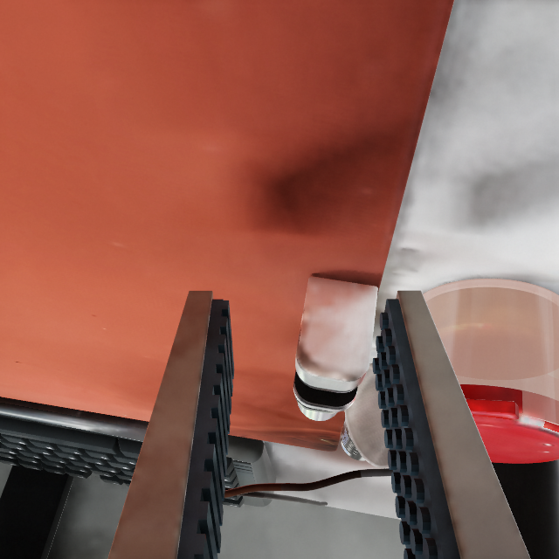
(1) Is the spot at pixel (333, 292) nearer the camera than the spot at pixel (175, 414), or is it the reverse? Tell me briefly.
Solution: The spot at pixel (175, 414) is nearer the lens.
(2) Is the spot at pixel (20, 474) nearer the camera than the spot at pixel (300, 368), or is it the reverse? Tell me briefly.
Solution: The spot at pixel (300, 368) is nearer the lens.
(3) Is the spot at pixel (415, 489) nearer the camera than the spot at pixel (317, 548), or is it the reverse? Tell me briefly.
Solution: The spot at pixel (415, 489) is nearer the lens.
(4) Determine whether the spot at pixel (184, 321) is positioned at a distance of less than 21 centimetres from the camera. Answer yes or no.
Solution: Yes.
